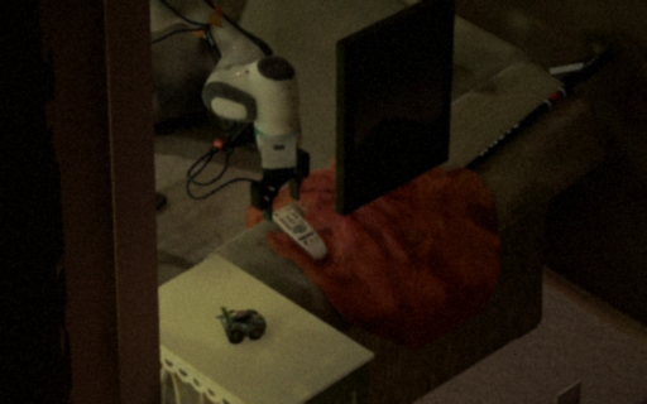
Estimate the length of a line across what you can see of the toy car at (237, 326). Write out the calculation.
True size ≈ 7.9 cm
Edge pixels: (222, 325), (265, 328)
Apparent size = √((265 - 222)² + (328 - 325)²) = 43 px
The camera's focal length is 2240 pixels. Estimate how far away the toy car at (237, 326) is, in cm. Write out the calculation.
Distance from the camera = focal length × true size / apparent size = 2240 × 7.9 / 43 = 411.5 cm
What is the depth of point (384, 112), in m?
3.600
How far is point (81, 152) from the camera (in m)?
3.158
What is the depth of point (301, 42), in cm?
490.9
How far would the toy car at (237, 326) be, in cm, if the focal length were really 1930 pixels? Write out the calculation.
Distance from the camera = focal length × true size / apparent size = 1930 × 7.9 / 43 = 354.6 cm
